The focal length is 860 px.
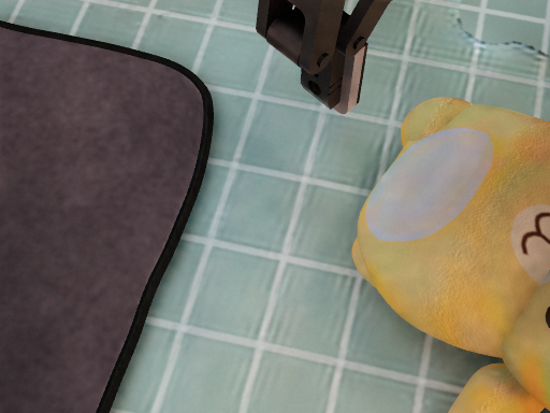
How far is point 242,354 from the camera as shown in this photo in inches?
16.40

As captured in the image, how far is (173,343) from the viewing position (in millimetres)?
419

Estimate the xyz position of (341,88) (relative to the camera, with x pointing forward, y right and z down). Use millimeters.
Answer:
(315, 24, -43)

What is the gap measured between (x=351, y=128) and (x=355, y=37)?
0.658ft

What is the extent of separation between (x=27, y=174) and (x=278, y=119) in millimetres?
140

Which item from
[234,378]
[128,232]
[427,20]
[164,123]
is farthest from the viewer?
[427,20]

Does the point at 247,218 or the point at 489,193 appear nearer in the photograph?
the point at 489,193

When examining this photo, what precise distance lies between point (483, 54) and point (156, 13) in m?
0.198

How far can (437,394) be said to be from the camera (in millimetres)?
407

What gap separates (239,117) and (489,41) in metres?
0.158

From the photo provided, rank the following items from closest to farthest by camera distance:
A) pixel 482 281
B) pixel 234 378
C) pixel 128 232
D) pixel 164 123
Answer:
pixel 482 281, pixel 234 378, pixel 128 232, pixel 164 123

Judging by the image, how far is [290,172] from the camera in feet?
1.535

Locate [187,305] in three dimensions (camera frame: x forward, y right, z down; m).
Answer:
(0.429, -0.043, 0.049)

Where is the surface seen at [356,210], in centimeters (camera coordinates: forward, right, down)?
(45.6, 4.3, 0.2)

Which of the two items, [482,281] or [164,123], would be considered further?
[164,123]

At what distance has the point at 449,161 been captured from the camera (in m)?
0.393

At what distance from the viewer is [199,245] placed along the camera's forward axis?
0.446 m

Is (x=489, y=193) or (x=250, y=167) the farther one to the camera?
(x=250, y=167)

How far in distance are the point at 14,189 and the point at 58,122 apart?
4.7 cm

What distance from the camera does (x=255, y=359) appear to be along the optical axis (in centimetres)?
41.5

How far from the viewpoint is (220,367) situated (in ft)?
1.356

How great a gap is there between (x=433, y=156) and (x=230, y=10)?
0.607 ft

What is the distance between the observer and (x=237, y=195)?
0.461 metres
